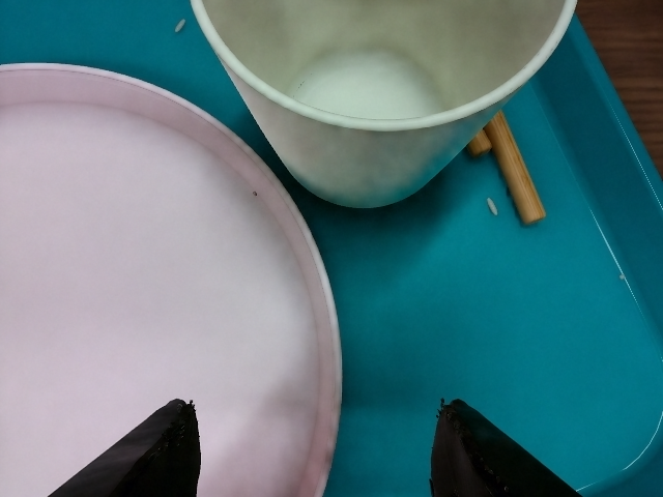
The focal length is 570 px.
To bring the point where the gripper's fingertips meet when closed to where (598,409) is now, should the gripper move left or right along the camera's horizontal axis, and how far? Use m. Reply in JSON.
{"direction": "right", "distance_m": 0.082}

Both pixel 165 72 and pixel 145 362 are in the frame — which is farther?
pixel 165 72

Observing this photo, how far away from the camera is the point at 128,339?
173 millimetres

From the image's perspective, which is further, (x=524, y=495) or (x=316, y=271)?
(x=316, y=271)

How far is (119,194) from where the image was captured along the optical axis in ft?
0.601

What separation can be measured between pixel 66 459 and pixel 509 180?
159mm

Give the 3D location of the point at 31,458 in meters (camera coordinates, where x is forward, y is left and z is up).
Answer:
(0.166, 0.088, -0.061)

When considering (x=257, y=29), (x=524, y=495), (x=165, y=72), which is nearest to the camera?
(x=524, y=495)

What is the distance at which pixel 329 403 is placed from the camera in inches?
5.96

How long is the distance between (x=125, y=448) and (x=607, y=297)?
6.13 inches

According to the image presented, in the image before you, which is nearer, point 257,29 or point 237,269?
point 257,29

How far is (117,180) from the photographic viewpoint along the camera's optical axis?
0.605 feet

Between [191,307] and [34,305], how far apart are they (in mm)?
49

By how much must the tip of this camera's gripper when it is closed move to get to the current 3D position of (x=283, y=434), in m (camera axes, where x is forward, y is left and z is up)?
(0.073, 0.012, -0.024)

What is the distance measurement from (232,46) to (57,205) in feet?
0.294

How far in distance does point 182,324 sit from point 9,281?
57 millimetres

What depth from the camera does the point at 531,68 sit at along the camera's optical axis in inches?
4.03

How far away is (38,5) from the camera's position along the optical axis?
0.665ft

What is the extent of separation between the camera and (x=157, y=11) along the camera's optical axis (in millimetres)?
202

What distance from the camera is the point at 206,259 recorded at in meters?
0.178

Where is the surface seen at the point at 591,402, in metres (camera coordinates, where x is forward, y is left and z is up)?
(0.171, -0.078, -0.046)

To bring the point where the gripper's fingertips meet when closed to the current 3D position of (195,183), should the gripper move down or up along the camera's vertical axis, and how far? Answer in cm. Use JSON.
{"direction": "up", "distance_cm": 5.1}

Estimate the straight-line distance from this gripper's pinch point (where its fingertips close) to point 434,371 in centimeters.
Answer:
8.8

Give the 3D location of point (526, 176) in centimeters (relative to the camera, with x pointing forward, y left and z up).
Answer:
(18.0, -6.2, 2.3)

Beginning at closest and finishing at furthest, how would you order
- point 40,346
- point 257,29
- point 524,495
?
point 524,495 < point 257,29 < point 40,346

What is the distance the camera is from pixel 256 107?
0.116 meters

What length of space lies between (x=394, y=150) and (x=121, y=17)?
0.139 metres
